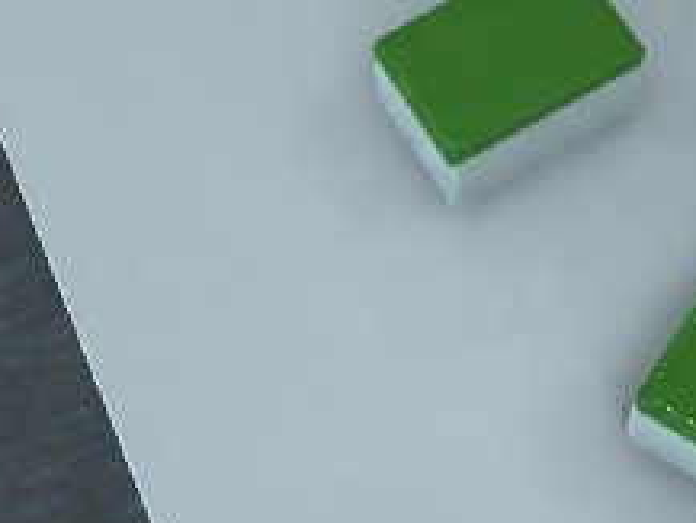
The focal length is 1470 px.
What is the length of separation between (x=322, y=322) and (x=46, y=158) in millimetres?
86

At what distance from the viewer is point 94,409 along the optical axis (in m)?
1.14

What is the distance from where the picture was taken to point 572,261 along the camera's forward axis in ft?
1.15

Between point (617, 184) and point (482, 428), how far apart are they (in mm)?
69

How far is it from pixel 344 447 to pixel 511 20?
10.6 centimetres

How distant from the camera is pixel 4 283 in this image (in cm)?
119.6

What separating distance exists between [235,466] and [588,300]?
9.0cm

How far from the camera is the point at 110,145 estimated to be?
0.38 meters

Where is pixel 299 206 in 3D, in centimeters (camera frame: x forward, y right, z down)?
(36.2, -1.2, -1.3)

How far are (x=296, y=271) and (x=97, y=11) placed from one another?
0.312 ft

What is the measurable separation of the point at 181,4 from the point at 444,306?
0.11 m

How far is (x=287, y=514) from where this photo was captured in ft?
1.08

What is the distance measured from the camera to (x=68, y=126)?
0.38 m

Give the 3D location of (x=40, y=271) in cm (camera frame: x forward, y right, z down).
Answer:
(119.7, -25.3, 0.8)

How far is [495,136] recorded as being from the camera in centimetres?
33.6

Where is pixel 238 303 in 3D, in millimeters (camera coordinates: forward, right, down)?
(353, -26, 10)

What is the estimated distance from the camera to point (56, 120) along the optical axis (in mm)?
379

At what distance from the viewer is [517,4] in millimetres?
348
